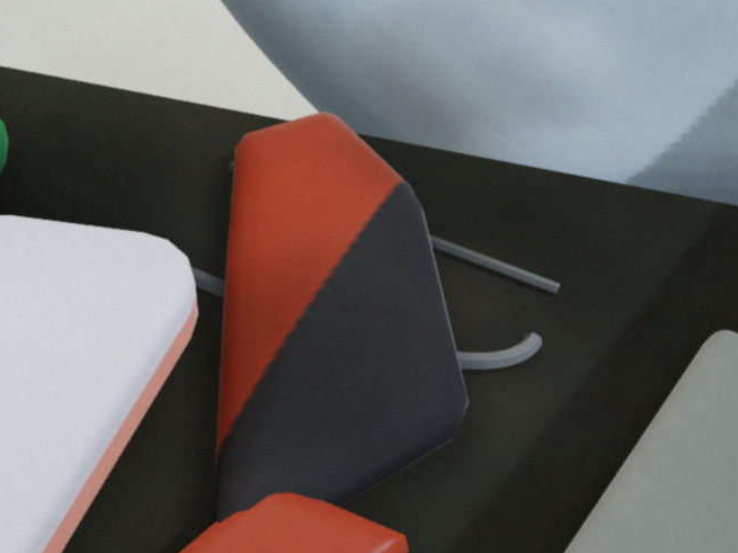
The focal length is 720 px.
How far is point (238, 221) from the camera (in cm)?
11.5
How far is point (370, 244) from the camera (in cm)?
11.2
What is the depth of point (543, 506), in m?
0.103
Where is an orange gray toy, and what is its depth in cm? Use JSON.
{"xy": [337, 271], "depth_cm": 10.8}
